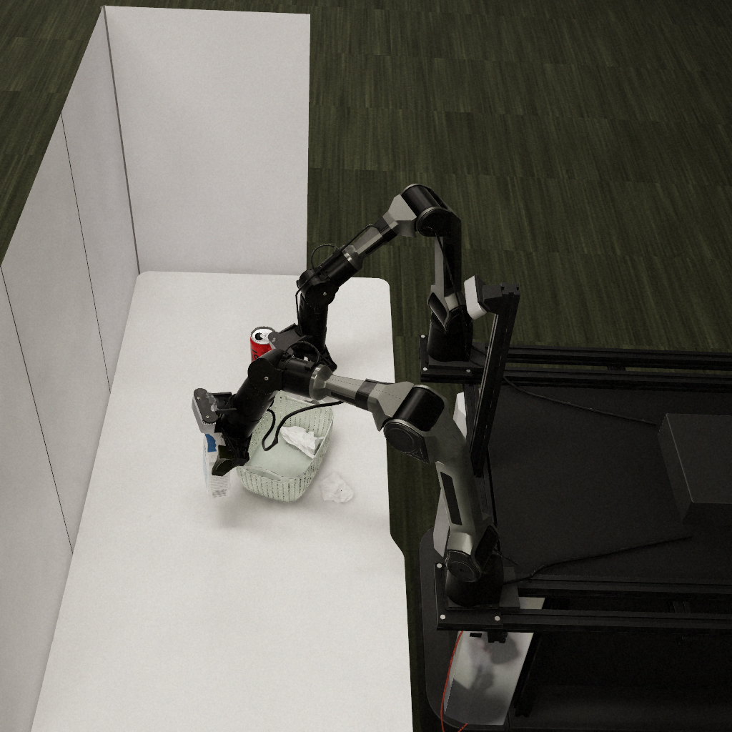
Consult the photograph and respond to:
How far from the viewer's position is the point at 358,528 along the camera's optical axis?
6.086 feet

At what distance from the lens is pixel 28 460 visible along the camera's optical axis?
58.85 inches

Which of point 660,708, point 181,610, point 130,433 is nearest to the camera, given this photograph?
point 181,610

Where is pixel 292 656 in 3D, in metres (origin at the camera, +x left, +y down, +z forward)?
(0.124, 0.488, 1.660)

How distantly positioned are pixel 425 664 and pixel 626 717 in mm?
452

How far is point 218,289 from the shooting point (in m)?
2.325

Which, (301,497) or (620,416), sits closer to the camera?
(301,497)

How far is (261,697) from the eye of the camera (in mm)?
1605

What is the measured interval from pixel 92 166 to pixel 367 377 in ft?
2.344

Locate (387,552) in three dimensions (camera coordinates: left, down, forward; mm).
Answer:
(-39, 343, 1820)

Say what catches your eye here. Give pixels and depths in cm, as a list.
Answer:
- white crumpled tissue (291, 435): 196.8 cm

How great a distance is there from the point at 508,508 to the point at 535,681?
1.294 ft

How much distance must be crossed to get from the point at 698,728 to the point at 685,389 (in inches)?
28.88

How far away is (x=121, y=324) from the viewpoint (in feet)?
7.137

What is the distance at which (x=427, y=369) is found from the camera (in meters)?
2.134

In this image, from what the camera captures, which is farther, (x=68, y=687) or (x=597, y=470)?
(x=597, y=470)

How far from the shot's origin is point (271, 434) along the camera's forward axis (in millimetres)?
2006

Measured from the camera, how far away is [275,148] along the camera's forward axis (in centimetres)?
213.7
